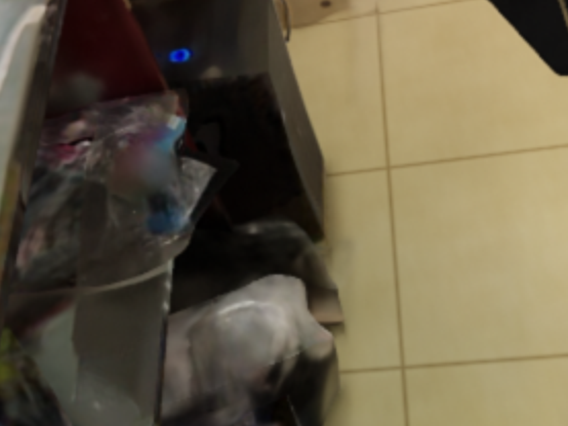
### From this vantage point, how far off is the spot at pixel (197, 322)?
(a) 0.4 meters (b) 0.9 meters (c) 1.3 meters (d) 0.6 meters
c

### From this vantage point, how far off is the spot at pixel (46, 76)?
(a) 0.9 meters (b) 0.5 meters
a

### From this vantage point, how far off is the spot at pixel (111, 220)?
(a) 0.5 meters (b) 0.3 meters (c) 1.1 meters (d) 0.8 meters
c

